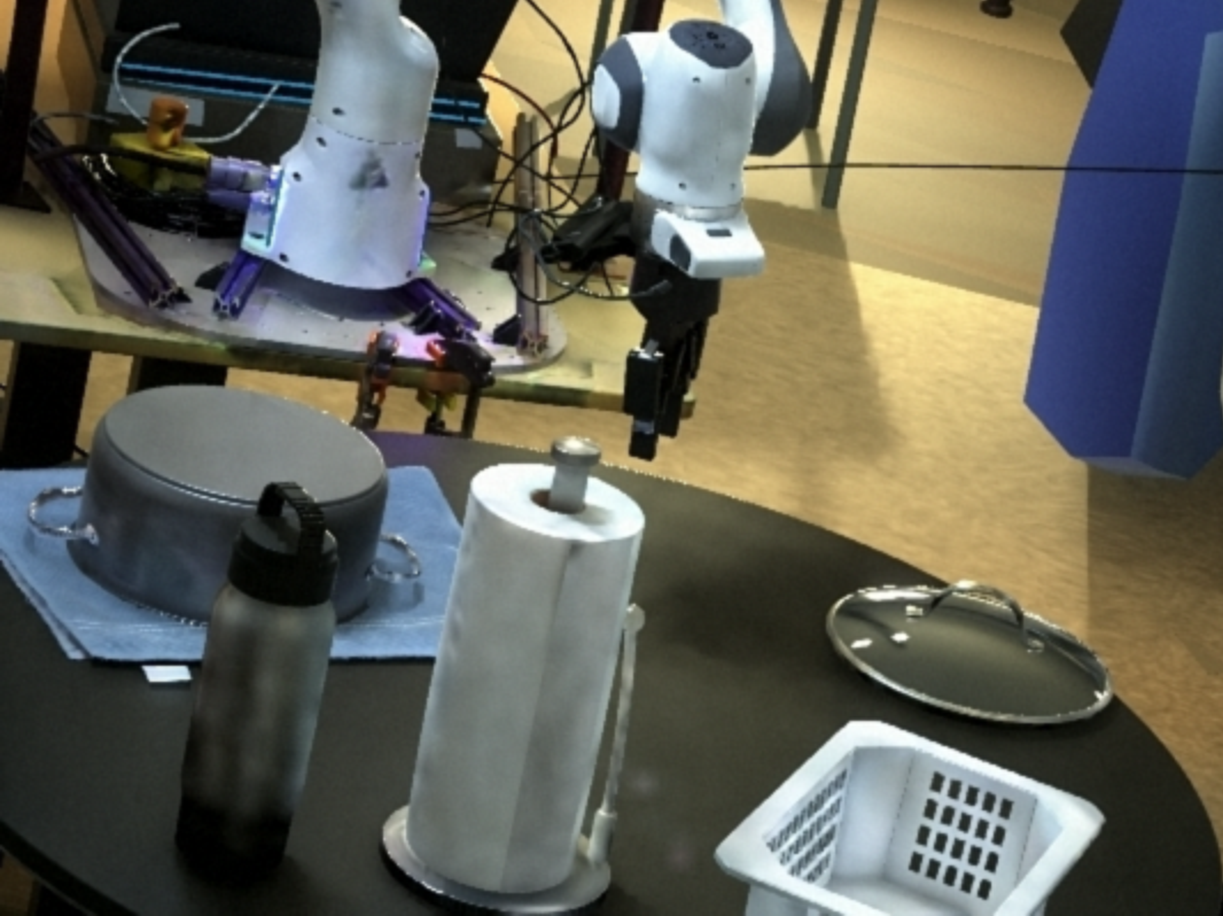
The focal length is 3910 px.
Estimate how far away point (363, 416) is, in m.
3.60
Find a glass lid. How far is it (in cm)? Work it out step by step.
Location: (1054, 687)
Opposite edges: (831, 606), (1110, 699)
Span in pixels = √((1110 − 831)² + (699 − 606)²) = 294 px
Physical span ≈ 25.2 cm
Distance = focal length × physical span / span in pixels = 3910 × 25.2 / 294 = 335.1 cm
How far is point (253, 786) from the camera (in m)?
2.70
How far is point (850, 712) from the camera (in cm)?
320.7
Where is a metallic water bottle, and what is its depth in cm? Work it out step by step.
Location: (271, 687)
Opposite edges: (190, 719), (312, 743)
Span in pixels = √((312 − 190)² + (743 − 719)²) = 124 px
Physical span ≈ 8.6 cm
Distance = focal length × physical span / span in pixels = 3910 × 8.6 / 124 = 271.2 cm
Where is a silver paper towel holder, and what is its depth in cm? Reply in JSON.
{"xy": [460, 901], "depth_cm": 274.4}
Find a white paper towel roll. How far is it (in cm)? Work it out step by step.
Location: (492, 699)
Opposite edges: (436, 661), (610, 696)
Span in pixels = √((610 − 436)² + (696 − 661)²) = 177 px
Physical span ≈ 12.5 cm
Distance = focal length × physical span / span in pixels = 3910 × 12.5 / 177 = 276.1 cm
